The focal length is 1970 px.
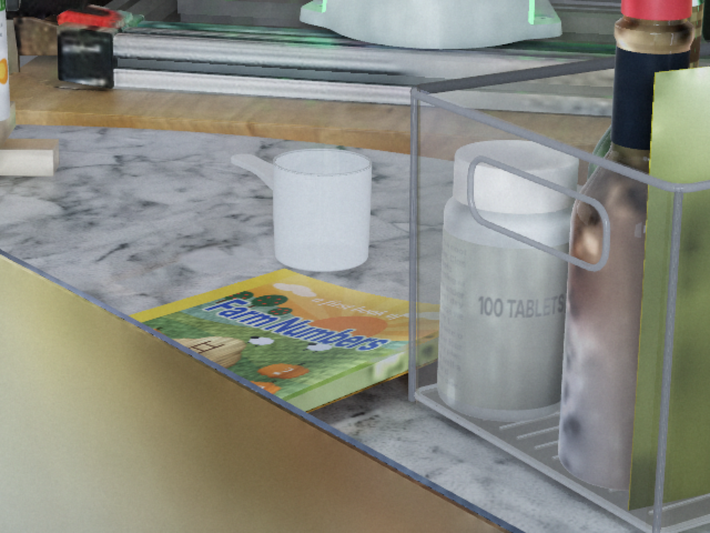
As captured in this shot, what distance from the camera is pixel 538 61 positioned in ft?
4.33

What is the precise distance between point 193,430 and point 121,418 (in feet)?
0.11

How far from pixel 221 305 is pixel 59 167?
268mm

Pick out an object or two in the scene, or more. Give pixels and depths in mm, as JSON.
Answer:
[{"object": "wooden block", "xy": [21, 157], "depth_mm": 1060}]

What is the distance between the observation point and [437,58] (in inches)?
52.34

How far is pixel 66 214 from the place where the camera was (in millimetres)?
1000

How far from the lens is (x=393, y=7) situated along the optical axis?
1345mm

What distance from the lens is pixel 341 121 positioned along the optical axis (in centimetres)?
130.0

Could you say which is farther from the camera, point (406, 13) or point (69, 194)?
point (406, 13)

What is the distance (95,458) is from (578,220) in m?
0.21

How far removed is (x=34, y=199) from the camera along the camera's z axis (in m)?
1.02

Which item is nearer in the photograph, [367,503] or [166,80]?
[367,503]

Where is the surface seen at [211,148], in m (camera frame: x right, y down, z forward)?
(-0.082, -0.068, 1.127)

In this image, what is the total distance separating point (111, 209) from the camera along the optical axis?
1.01m

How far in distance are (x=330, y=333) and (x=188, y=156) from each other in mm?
331

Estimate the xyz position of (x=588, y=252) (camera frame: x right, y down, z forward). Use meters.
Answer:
(0.079, -0.005, 0.664)

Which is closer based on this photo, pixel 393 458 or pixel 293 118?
pixel 393 458

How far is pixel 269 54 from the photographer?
1.35m
